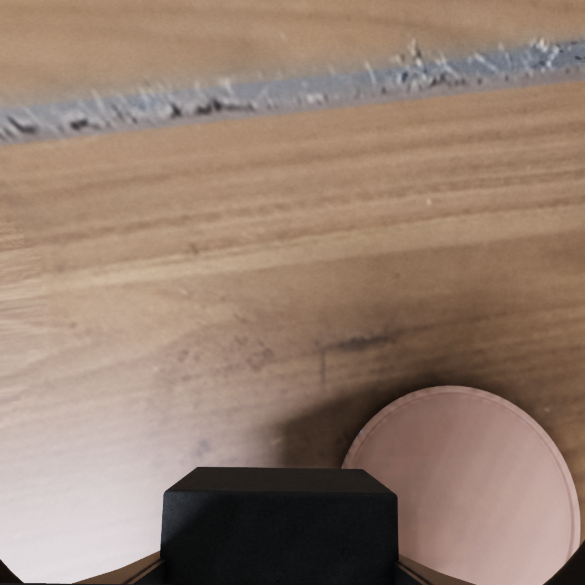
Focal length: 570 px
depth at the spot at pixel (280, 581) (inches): 4.9
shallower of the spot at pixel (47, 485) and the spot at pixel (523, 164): spot at pixel (47, 485)
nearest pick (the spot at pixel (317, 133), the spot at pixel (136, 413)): spot at pixel (136, 413)
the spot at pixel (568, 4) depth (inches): 11.1
